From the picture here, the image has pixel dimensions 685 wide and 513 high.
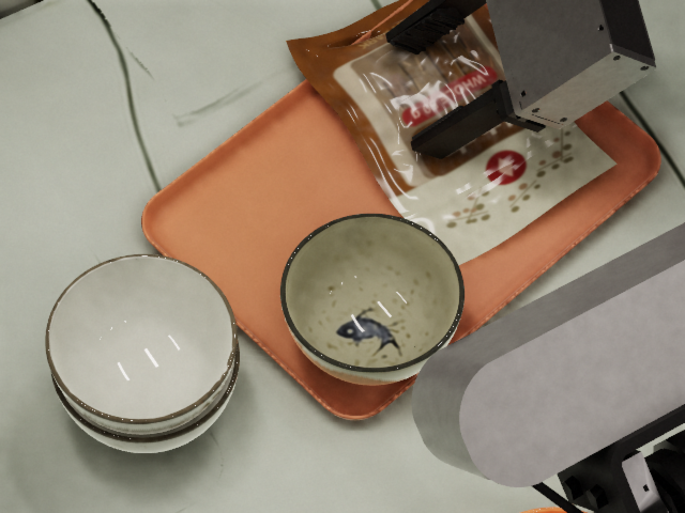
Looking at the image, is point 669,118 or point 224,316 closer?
point 224,316

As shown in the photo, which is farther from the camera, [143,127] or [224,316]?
[143,127]

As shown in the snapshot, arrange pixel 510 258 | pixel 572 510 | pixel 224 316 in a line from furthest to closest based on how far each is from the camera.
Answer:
pixel 510 258 → pixel 224 316 → pixel 572 510

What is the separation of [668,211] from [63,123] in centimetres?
41.1

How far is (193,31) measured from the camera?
1.65 m

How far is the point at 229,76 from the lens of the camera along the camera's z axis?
1630 millimetres

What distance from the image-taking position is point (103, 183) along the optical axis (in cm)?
158.3

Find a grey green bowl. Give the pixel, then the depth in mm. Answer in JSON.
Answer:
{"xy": [379, 276], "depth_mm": 1528}

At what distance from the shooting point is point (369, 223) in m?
1.51

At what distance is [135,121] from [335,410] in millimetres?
265

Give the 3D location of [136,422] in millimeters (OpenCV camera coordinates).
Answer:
(-121, 98, 1398)

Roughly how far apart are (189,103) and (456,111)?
0.20 m

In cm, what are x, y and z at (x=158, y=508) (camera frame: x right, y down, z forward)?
(-11.3, 15.5, 146.0)

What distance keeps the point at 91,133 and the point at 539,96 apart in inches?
12.62

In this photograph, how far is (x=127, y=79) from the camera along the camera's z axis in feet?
5.34

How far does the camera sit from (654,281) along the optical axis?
2.459ft

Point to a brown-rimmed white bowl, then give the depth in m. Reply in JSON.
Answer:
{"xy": [124, 350], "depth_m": 1.478}

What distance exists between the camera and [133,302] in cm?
147.7

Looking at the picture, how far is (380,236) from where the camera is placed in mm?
1514
